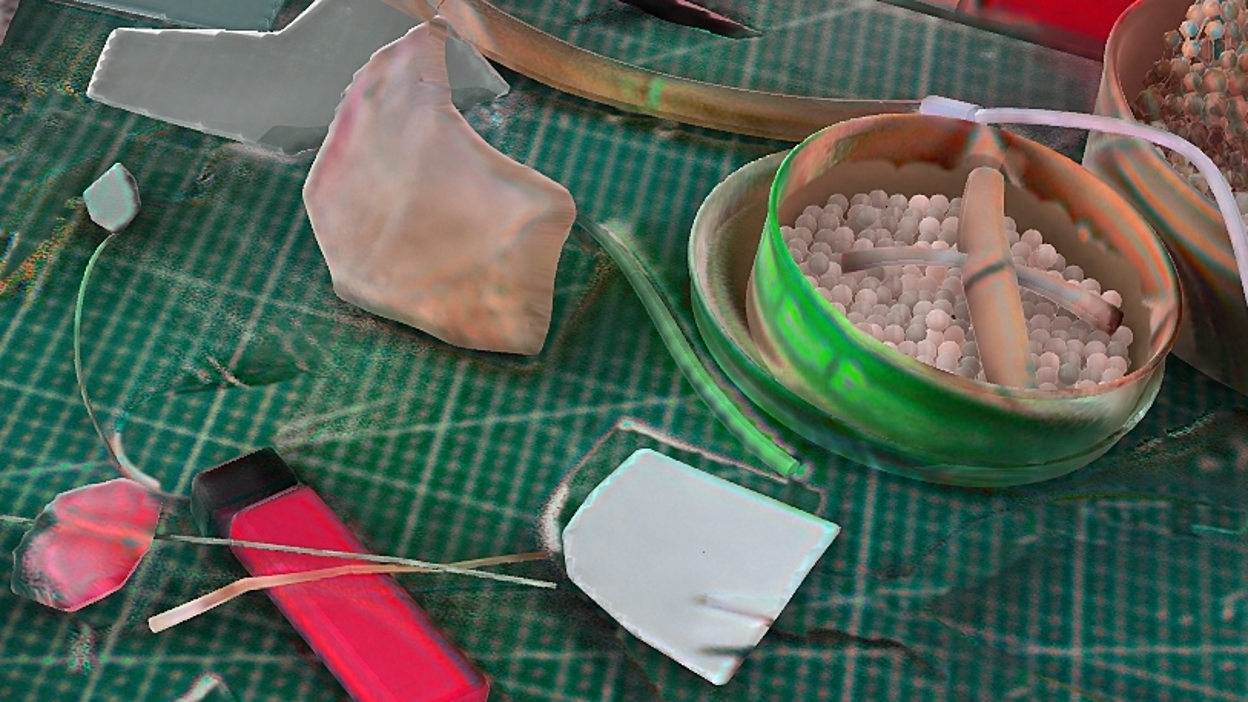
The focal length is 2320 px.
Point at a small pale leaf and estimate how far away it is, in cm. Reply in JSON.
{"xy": [111, 197], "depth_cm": 56.3}
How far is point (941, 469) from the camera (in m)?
0.546
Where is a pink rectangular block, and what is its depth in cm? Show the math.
Position in the image: (358, 615)
Opposite edges: (337, 680), (423, 609)
Apparent span = √((423 − 337)² + (680 − 609)²) = 112 px
True span ≈ 2.3 cm
Depth = focal length × true span ÷ apparent span = 2320 × 2.3 ÷ 112 = 47.6 cm
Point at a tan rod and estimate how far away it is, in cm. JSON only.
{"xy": [981, 235], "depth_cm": 57.0}
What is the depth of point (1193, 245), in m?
0.581
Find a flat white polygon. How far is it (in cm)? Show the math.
Position in the image: (685, 530)
Opposite edges: (601, 482), (780, 612)
Apparent span = √((780 − 601)² + (612 − 482)²) = 221 px
True span ≈ 5.2 cm
Depth = focal length × true span ÷ apparent span = 2320 × 5.2 ÷ 221 = 54.6 cm
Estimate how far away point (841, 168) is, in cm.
59.4
